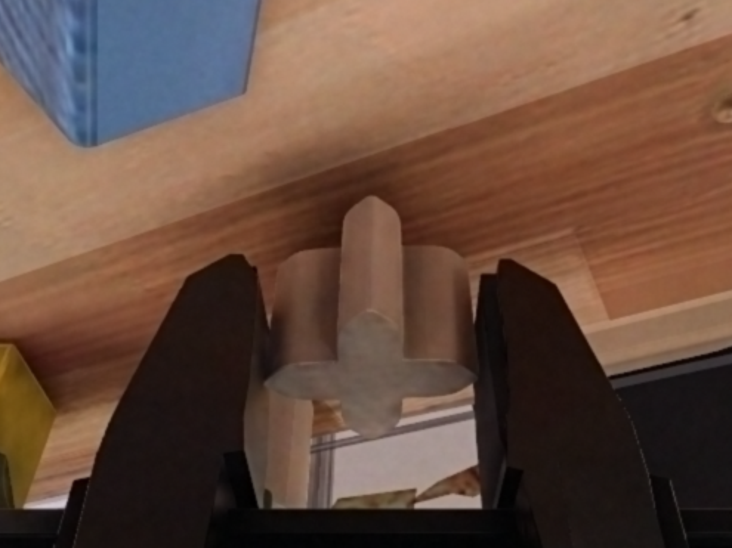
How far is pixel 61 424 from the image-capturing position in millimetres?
200

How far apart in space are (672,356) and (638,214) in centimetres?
4.7

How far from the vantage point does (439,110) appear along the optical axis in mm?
125

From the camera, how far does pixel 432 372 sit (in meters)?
0.121

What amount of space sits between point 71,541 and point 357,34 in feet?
0.256

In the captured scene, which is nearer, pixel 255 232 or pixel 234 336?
pixel 234 336

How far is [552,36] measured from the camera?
11.5cm

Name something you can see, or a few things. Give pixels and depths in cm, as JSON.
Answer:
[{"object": "wooden plus", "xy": [367, 310], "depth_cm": 11.1}]

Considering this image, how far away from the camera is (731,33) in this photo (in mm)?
113

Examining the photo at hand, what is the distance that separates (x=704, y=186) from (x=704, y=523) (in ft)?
0.200

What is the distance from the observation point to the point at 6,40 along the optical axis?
0.354 feet

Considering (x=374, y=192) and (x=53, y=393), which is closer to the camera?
(x=374, y=192)

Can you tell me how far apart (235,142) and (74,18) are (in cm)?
4.2

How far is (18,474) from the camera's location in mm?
176

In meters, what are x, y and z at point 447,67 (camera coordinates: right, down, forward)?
(0.013, -0.032, 0.119)

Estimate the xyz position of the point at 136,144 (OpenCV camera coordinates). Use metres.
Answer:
(-0.038, -0.022, 0.132)

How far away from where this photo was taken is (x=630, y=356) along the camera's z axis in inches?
6.88

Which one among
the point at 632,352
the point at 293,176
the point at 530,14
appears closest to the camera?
the point at 530,14
